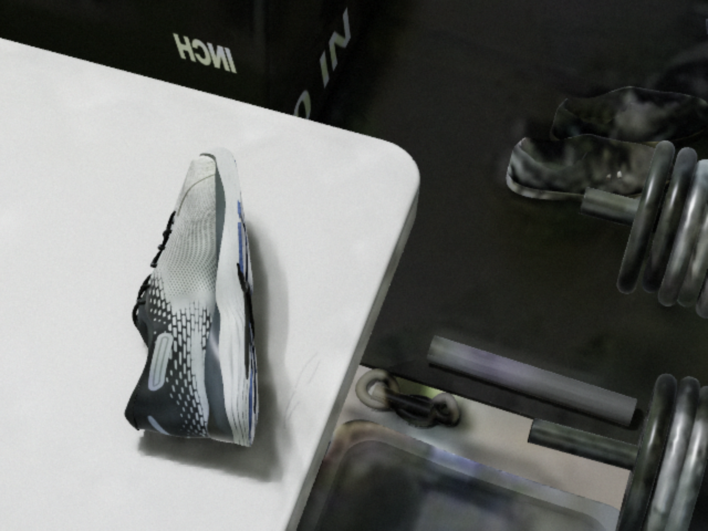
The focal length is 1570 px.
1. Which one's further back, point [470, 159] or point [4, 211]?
Point [470, 159].
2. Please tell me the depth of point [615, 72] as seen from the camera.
Approx. 282 cm.
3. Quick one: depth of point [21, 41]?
Approx. 247 cm.
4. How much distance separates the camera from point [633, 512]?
Approx. 133 cm.
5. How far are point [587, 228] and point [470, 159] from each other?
Approx. 24 cm.
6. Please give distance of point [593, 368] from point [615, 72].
Approx. 65 cm.
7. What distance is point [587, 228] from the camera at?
Approx. 260 cm.
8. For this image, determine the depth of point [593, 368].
Approx. 243 cm.
